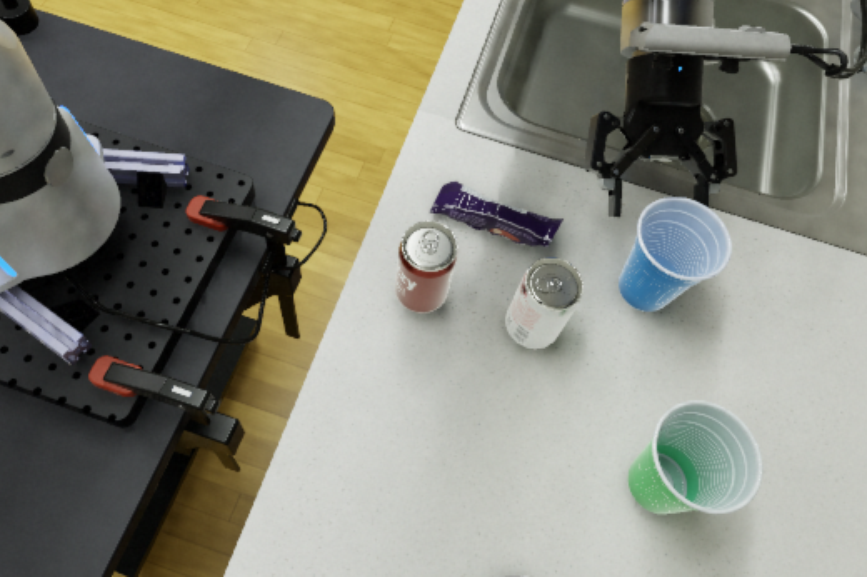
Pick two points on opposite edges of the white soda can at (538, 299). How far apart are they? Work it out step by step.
Actual size ≈ 5.5 cm
Edges: (517, 289), (570, 315)
Size in the image = sqrt((570 - 517)^2 + (315 - 289)^2) = 59 px
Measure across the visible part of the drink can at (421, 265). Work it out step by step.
Actual size ≈ 5.3 cm
Edges: (398, 260), (453, 273)
Size in the image = sqrt((453 - 398)^2 + (273 - 260)^2) = 57 px
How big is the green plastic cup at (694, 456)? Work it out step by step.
Actual size ≈ 10.4 cm
Edges: (636, 456), (761, 456)
Size in the image = 761 - 636 = 125 px
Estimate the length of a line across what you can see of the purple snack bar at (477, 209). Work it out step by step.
Actual size ≈ 13.8 cm
Edges: (437, 195), (553, 236)
Size in the image = sqrt((553 - 437)^2 + (236 - 195)^2) = 123 px
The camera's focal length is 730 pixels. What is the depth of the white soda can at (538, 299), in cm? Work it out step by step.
Distance from the camera = focal length * actual size / size in the image = 730 * 5.5 / 59 = 68.1 cm
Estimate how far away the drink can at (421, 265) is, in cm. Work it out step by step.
Distance from the camera = focal length * actual size / size in the image = 730 * 5.3 / 57 = 67.9 cm
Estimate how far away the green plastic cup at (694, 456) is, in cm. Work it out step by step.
Distance from the camera = focal length * actual size / size in the image = 730 * 10.4 / 125 = 60.7 cm
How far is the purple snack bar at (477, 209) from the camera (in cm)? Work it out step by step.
Distance from the camera = focal length * actual size / size in the image = 730 * 13.8 / 123 = 81.9 cm
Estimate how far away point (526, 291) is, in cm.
67.3
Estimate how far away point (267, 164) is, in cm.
85.9
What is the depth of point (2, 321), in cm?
71.4
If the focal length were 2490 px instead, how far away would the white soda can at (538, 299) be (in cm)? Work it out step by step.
Distance from the camera = focal length * actual size / size in the image = 2490 * 5.5 / 59 = 232.1 cm
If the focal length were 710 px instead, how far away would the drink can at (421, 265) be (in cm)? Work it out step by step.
Distance from the camera = focal length * actual size / size in the image = 710 * 5.3 / 57 = 66.0 cm
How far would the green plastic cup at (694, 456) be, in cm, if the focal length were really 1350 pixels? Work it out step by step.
Distance from the camera = focal length * actual size / size in the image = 1350 * 10.4 / 125 = 112.3 cm
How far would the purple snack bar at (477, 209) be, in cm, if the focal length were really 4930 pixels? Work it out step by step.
Distance from the camera = focal length * actual size / size in the image = 4930 * 13.8 / 123 = 553.1 cm
